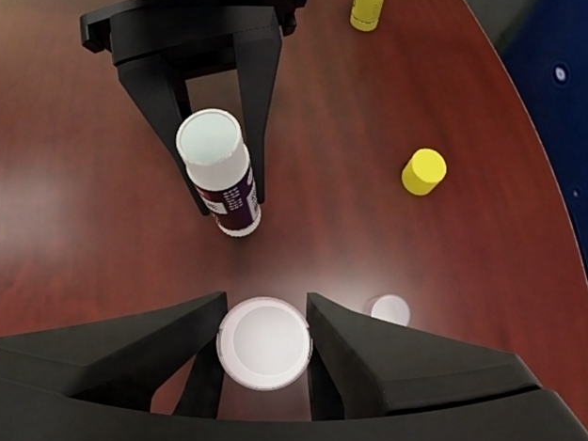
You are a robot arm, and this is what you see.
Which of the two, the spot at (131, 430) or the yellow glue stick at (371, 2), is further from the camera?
the yellow glue stick at (371, 2)
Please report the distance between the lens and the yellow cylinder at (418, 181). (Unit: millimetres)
238 millimeters
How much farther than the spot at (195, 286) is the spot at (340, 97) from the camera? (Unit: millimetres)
43 millimeters
